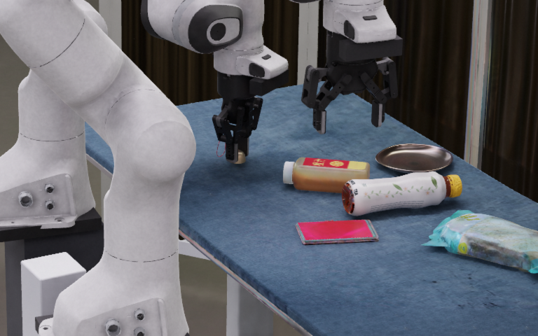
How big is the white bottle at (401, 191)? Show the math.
Actual span ≈ 19.2 cm
Opposite edges: (342, 199), (451, 186)
Apparent span = √((451 − 342)² + (199 − 186)²) = 110 px
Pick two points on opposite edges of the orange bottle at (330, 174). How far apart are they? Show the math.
Actual span ≈ 5.9 cm
Opposite edges: (329, 192), (332, 159)
Apparent span = √((332 − 329)² + (192 − 159)²) = 33 px
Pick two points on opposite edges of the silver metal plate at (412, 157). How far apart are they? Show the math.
Actual span ≈ 14.1 cm
Opposite edges: (375, 158), (453, 158)
Apparent span = 453 − 375 = 78 px
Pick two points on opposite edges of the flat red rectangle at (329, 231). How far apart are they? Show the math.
Actual span ≈ 13.2 cm
Opposite edges: (297, 233), (375, 230)
Apparent span = √((375 − 297)² + (233 − 230)²) = 78 px
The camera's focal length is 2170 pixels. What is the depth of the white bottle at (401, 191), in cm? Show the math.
Distance = focal length × actual span ÷ apparent span = 2170 × 19.2 ÷ 110 = 378.8 cm
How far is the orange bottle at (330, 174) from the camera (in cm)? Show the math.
Distance = focal length × actual span ÷ apparent span = 2170 × 5.9 ÷ 33 = 388.0 cm
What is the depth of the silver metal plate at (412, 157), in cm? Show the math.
Distance = focal length × actual span ÷ apparent span = 2170 × 14.1 ÷ 78 = 392.3 cm
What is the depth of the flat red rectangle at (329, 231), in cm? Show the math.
Distance = focal length × actual span ÷ apparent span = 2170 × 13.2 ÷ 78 = 367.2 cm
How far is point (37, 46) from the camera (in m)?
2.99
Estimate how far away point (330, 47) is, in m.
3.21
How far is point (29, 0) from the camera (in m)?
2.97
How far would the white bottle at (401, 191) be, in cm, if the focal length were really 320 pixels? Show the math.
Distance = focal length × actual span ÷ apparent span = 320 × 19.2 ÷ 110 = 55.9 cm
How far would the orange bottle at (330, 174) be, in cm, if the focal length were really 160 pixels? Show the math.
Distance = focal length × actual span ÷ apparent span = 160 × 5.9 ÷ 33 = 28.6 cm
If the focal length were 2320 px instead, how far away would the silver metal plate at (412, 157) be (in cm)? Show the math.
Distance = focal length × actual span ÷ apparent span = 2320 × 14.1 ÷ 78 = 419.4 cm
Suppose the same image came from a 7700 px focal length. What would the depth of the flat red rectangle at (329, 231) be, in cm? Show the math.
Distance = focal length × actual span ÷ apparent span = 7700 × 13.2 ÷ 78 = 1303.1 cm
